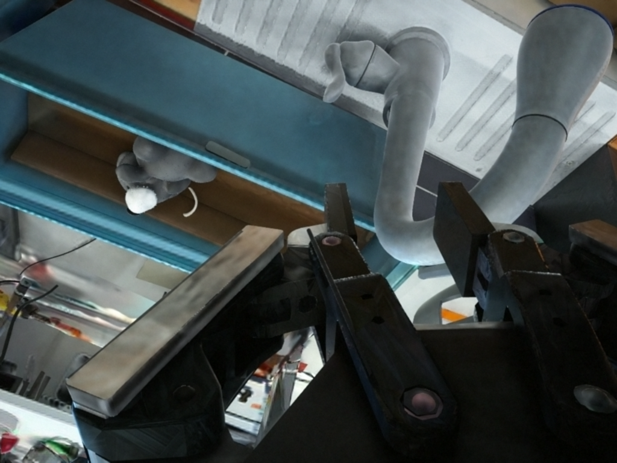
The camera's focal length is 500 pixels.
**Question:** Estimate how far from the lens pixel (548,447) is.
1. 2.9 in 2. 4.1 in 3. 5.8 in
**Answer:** 1.

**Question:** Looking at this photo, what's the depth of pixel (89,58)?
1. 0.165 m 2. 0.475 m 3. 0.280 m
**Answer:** 3.

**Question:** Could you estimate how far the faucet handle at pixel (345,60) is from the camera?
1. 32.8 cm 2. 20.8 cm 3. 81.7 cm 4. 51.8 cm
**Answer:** 1.

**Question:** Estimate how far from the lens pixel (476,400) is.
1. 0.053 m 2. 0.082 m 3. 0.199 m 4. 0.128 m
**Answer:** 2.

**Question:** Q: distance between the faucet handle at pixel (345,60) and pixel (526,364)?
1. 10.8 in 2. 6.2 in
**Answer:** 1.

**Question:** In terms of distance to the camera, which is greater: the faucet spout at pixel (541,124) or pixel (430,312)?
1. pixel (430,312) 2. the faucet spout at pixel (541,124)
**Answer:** 1.

